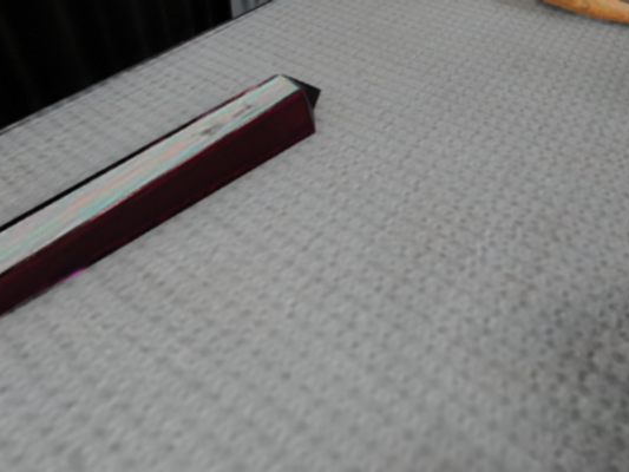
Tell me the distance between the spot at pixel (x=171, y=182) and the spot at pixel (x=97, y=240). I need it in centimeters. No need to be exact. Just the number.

4

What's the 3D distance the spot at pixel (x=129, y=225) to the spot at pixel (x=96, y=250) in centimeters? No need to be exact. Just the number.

2

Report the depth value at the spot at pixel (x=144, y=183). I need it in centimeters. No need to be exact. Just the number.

23

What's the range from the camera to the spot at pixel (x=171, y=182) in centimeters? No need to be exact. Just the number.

24

